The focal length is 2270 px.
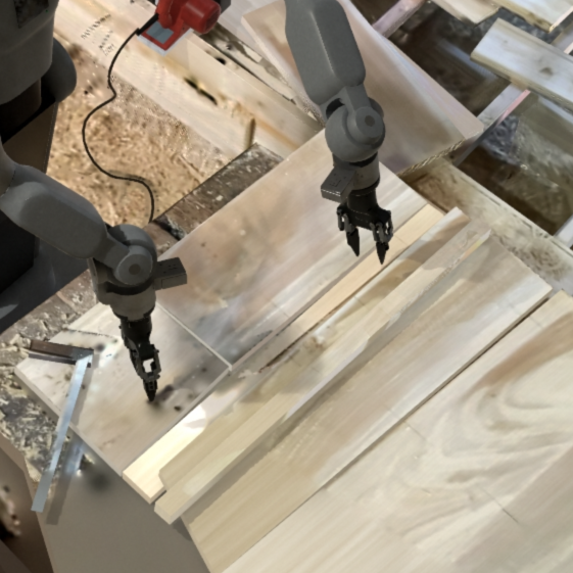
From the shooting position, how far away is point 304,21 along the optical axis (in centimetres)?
367.8

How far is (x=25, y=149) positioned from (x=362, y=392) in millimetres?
755

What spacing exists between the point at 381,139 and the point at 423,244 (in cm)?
36.0

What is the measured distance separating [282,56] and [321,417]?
4.105 feet

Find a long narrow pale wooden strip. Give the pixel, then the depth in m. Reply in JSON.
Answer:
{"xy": [361, 331], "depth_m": 3.831}

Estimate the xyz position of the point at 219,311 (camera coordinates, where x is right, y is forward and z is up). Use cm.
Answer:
(-11.5, 388.4, -4.2)

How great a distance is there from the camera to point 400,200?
4.060 meters

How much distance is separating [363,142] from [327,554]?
2.173 feet

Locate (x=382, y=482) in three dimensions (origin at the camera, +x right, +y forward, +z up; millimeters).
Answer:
(157, 3709, -321)

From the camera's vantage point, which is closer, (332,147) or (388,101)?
(332,147)

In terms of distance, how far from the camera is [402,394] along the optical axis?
12.493 feet

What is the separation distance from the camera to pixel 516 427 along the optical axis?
12.455ft

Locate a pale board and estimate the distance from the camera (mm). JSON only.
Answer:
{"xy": [555, 81], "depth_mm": 4908}

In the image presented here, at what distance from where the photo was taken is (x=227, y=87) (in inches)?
190.66

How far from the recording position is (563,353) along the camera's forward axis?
153.15 inches

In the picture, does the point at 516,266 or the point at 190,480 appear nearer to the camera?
the point at 190,480

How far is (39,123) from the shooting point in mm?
3982

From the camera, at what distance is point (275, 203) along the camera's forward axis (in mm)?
4026

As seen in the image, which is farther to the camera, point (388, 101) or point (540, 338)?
point (388, 101)

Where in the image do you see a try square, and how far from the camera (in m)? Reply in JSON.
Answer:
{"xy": [41, 350], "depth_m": 3.783}
